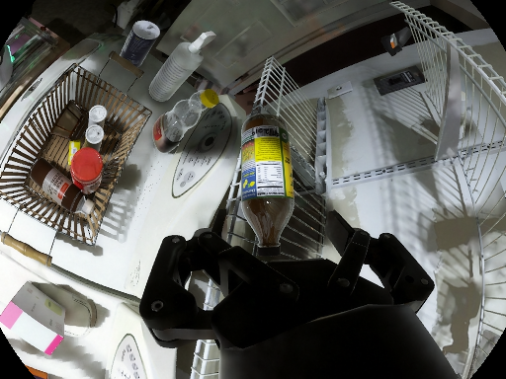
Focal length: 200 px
(1) Length of the bottle near (x=272, y=180)? No need to be exact.
Solution: roughly 17 cm
(2) Is it the slatted basket near (x=41, y=256) or the brown bottle near (x=42, y=172) that's farther from the camera?
Solution: the brown bottle
(3) Roughly how far is the slatted basket near (x=41, y=256) from the white bottle near (x=161, y=84) in the actual scene? No need to be exact.
Solution: roughly 49 cm
(4) Work out which of the bottle near (x=272, y=180) and the white bottle near (x=161, y=84) is closer to the camera.
Solution: the bottle
